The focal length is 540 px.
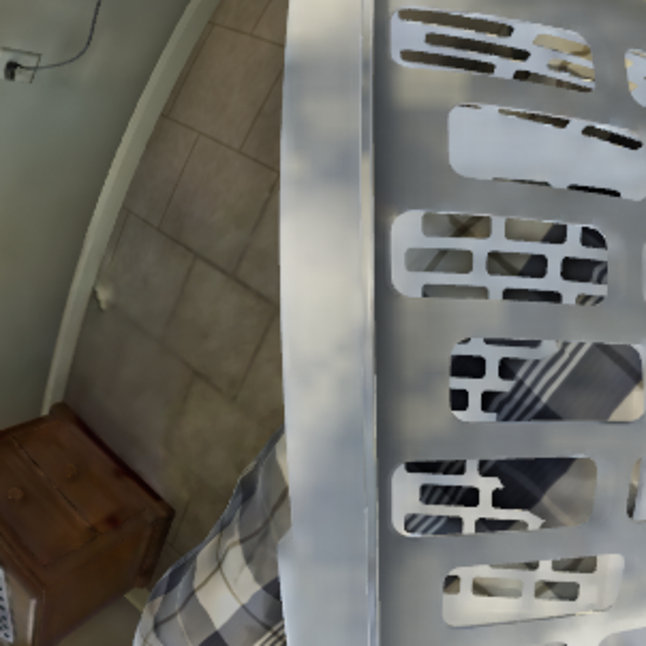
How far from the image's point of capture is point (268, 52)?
1367 millimetres

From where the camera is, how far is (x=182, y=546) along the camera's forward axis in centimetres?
168.3

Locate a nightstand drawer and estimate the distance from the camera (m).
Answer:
(103, 503), 1.514 m

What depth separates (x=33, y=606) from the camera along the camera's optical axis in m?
1.089

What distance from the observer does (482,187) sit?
0.457 feet

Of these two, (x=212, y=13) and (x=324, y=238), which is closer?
(x=324, y=238)

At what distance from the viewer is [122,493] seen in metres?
1.592

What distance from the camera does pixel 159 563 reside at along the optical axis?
1753 millimetres

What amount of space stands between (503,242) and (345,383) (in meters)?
0.391

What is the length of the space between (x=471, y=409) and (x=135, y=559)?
1.470m

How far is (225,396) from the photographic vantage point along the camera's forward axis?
4.991 feet

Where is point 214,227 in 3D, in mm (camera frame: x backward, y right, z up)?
(-1484, -297, 270)

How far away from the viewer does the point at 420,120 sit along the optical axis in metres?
0.140

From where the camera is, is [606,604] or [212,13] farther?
[212,13]

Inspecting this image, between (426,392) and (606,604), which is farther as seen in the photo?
(606,604)

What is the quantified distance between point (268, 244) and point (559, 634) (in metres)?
1.323

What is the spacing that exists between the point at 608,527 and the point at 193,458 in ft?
5.195

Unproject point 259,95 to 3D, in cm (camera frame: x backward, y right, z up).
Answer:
(-138.8, -17.8, 61.9)
